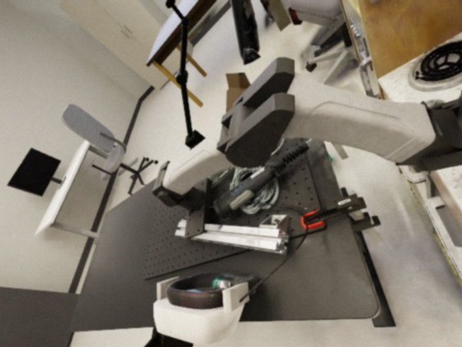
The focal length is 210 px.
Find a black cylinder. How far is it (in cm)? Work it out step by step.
Location: (242, 195)
Edges: (216, 213), (303, 142)
Span in pixels = √((303 - 216)² + (213 - 142)²) = 112 px
Physical span ≈ 24.6 cm
Distance from the camera = focal length × physical span / span in pixels = 210 × 24.6 / 112 = 46.1 cm
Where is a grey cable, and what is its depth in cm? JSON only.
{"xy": [267, 196], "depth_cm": 47.9}
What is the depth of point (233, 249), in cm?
49.6
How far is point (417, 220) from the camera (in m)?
0.868
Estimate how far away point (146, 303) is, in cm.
65.3
